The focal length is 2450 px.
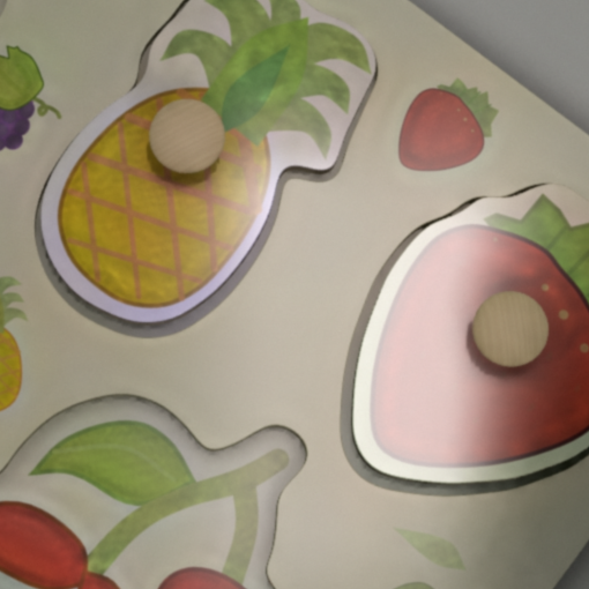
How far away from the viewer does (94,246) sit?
0.428m

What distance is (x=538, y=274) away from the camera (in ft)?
1.413

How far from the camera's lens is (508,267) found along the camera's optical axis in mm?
431

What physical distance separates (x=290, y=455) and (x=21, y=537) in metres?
0.048

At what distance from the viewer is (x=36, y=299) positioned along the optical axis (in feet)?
1.399

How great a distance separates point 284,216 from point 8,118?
0.051 metres

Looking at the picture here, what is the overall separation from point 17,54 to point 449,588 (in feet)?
0.394

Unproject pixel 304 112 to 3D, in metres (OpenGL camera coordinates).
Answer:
(0.002, 0.032, -0.433)

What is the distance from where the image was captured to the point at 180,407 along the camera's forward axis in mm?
425

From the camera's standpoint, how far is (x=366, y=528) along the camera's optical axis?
423 mm

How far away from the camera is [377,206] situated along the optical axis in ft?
1.416

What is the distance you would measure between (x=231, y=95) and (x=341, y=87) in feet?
0.064

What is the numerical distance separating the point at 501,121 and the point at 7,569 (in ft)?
0.383

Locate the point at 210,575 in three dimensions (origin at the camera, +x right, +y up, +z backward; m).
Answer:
(-0.014, -0.048, -0.424)

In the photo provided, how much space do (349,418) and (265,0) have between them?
0.249ft

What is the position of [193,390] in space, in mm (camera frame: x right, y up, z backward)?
(-18, -17, -425)

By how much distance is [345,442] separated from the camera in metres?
0.428

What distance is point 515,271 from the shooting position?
1.413 ft
